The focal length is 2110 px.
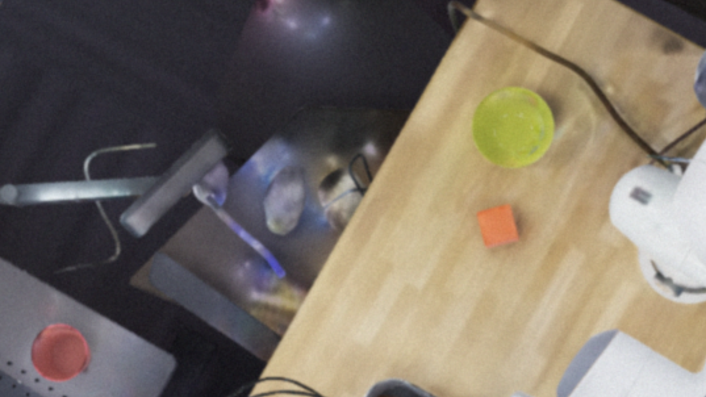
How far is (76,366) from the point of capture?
10.545ft

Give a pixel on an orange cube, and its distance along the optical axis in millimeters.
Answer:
(504, 232), 3127 millimeters

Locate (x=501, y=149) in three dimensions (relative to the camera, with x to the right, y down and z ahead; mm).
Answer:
(224, -74, 3189)

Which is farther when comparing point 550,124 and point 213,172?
point 213,172

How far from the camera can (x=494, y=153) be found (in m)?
3.18

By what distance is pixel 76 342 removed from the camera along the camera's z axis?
3218mm

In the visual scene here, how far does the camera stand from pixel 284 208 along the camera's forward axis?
11.052 feet

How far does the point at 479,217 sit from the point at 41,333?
2.214 ft

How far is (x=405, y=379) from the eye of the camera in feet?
10.06

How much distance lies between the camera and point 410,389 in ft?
10.09

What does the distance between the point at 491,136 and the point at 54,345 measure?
0.74 metres

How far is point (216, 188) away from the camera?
3.35m

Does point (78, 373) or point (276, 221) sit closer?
point (78, 373)

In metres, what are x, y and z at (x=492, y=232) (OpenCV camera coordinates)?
(0.206, 0.049, 3.129)

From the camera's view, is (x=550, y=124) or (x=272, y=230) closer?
(x=550, y=124)

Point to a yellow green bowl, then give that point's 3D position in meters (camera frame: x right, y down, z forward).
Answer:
(500, 125), at (0.222, -0.110, 3.196)

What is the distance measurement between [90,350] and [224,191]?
34.4 cm

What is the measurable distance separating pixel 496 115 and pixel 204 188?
1.613ft

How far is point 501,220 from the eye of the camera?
10.266 feet

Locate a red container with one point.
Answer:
(55, 362)
